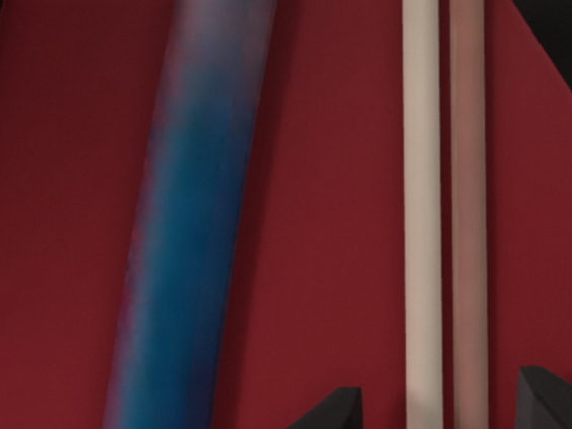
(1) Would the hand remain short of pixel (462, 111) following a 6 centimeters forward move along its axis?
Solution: no
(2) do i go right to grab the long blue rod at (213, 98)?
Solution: no
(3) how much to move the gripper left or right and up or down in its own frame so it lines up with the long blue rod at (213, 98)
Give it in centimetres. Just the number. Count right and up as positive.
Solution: -2.9, 3.4
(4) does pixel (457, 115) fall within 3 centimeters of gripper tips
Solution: no
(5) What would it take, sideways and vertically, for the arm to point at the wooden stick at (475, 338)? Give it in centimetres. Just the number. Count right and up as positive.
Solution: 0.5, 0.5
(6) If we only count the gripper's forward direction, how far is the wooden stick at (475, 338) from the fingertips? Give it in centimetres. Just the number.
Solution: 1.2
